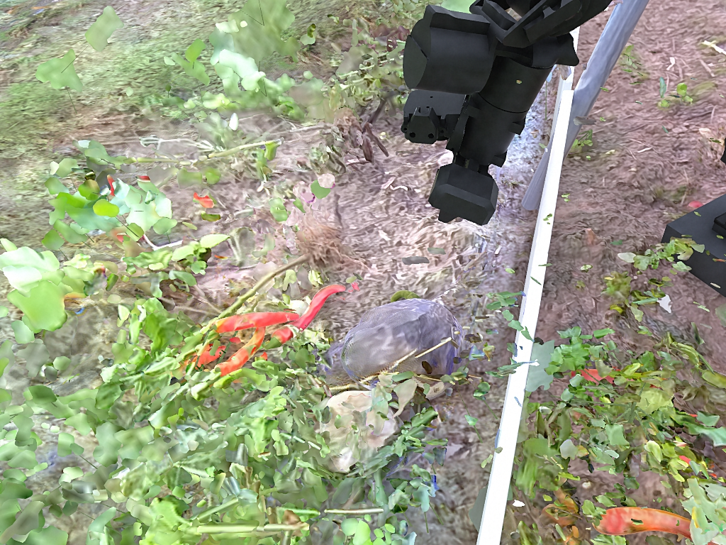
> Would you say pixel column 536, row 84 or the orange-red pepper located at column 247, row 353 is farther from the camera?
the orange-red pepper located at column 247, row 353
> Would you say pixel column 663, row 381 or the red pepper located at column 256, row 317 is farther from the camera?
the red pepper located at column 256, row 317
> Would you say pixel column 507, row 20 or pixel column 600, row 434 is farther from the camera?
pixel column 600, row 434
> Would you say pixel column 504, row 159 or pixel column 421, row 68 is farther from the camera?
pixel column 504, row 159
